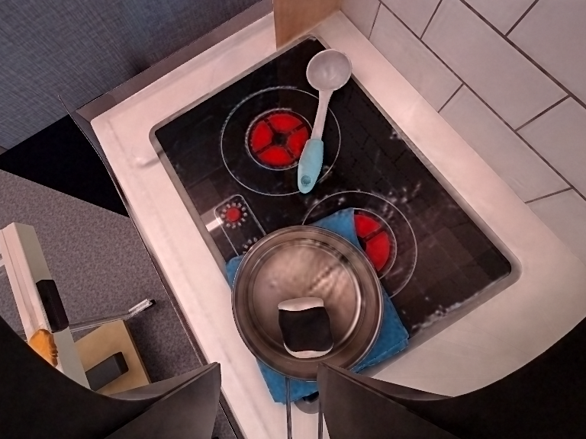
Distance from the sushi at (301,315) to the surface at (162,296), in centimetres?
80.8 centimetres.
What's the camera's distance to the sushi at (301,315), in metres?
0.165 metres.
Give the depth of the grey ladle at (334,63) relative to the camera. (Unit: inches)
9.4 inches.
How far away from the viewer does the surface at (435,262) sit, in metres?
0.211 metres.
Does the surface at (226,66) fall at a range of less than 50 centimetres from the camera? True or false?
True.
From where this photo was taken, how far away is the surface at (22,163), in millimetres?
303 millimetres.
